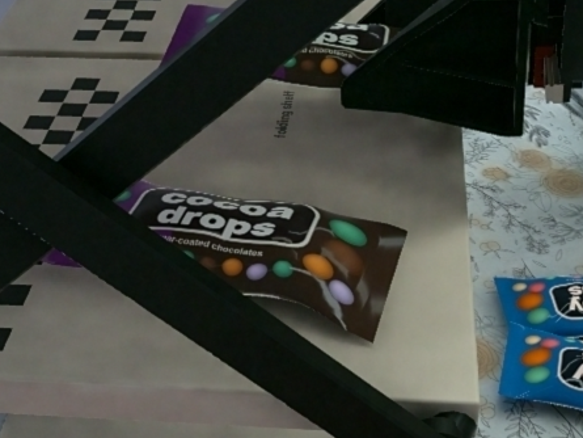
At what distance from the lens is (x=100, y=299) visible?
42.8 cm

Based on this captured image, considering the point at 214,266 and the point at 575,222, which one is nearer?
the point at 214,266

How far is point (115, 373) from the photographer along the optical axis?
396 millimetres

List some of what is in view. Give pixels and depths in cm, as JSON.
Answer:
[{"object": "blue candy bag", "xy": [562, 371], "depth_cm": 68.9}]

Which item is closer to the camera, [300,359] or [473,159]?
[300,359]

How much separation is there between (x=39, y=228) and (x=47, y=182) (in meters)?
0.017

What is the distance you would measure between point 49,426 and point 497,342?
29.5 centimetres

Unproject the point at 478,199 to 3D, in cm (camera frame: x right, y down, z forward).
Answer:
(14.7, -1.5, 87.0)

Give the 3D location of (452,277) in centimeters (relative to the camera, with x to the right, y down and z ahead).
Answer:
(6.3, 2.3, 43.2)

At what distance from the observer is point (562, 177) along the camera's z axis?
0.892 metres

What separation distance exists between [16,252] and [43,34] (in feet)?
0.945

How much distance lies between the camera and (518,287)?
2.514 feet

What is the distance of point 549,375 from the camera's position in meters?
0.689

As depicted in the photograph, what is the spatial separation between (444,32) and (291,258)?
0.120 meters

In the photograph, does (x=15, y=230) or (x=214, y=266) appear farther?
(x=214, y=266)

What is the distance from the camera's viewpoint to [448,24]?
0.457 m

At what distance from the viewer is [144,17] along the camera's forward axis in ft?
2.018

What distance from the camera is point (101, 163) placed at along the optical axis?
1.047 feet
